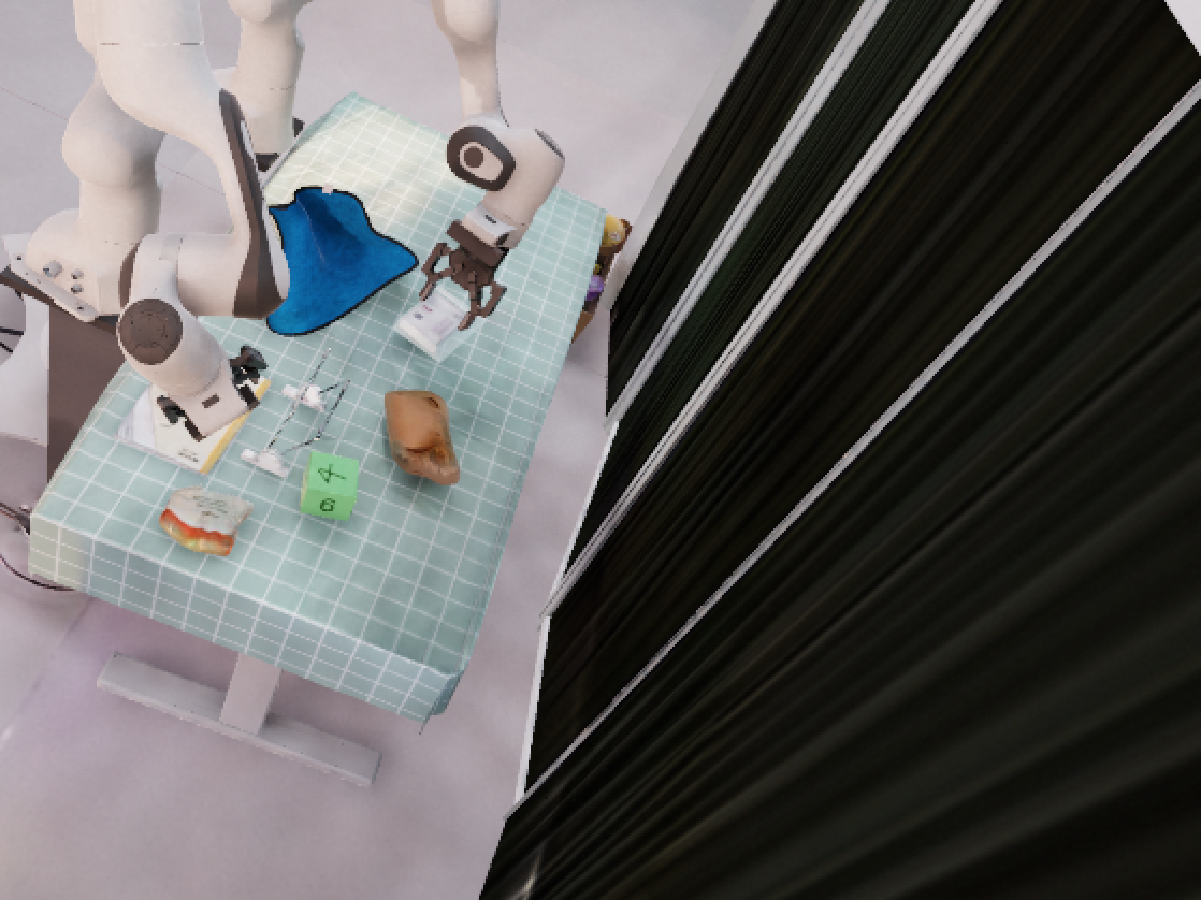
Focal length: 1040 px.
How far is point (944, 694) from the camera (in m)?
0.76
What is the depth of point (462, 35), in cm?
156.3
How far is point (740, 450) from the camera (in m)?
1.57
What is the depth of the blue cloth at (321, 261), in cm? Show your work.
True size ≈ 21.8 cm
Endpoints: (283, 204), (354, 309)
Size in pixels = sqrt((354 - 283)^2 + (309 - 204)^2) = 127 px
Depth = focal length * true size / size in pixels = 1040 * 21.8 / 127 = 178.5 cm
